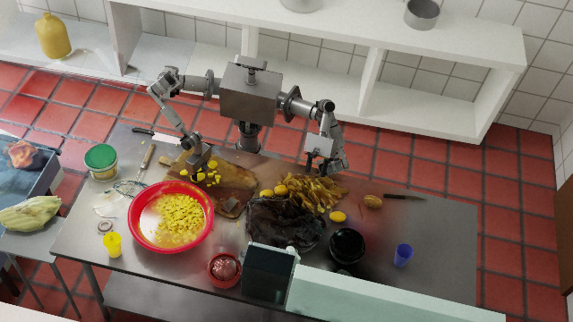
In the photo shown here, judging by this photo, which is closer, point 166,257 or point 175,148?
point 166,257

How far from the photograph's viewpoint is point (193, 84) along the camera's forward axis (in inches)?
113.48

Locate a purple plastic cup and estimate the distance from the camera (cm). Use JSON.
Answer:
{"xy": [403, 258], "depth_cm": 265.2}

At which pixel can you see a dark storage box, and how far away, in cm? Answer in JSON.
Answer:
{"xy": [260, 261], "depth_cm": 236.9}

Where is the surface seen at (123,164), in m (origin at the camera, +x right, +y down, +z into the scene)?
(-0.843, 0.016, 2.957)

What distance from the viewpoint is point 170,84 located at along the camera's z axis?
2.54 meters

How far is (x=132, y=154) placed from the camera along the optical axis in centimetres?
300.0

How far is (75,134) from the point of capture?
162.58 inches

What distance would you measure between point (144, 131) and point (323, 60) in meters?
1.87

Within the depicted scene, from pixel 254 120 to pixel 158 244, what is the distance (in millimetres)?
819

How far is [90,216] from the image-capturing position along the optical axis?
9.039ft

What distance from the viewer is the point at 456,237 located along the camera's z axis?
9.460ft

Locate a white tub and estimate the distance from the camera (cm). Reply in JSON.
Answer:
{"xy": [113, 168], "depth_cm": 283.5}

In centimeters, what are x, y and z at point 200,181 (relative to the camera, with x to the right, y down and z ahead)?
(-43.6, 10.2, 289.1)

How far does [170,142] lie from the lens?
306.8 cm

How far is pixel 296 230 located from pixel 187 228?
515 millimetres

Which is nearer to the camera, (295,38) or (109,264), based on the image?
(109,264)

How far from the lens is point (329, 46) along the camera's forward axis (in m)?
4.37

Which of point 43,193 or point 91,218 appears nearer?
point 91,218

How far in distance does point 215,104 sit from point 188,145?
6.194 feet

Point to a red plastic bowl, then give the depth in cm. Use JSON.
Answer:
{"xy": [196, 194], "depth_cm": 277.8}
